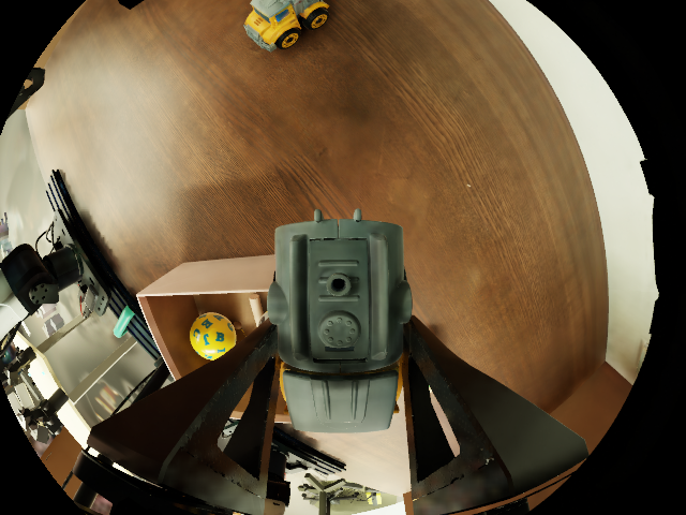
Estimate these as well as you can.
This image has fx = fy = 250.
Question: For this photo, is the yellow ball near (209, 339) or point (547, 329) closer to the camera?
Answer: the yellow ball near (209, 339)

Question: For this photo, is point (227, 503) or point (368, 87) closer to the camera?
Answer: point (227, 503)

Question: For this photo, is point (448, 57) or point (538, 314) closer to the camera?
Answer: point (448, 57)

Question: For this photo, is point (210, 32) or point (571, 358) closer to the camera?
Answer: point (210, 32)

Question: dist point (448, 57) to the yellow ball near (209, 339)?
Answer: 45.9 centimetres

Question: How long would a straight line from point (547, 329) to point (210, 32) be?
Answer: 72.6 centimetres

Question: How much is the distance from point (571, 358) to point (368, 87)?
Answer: 69.6 centimetres

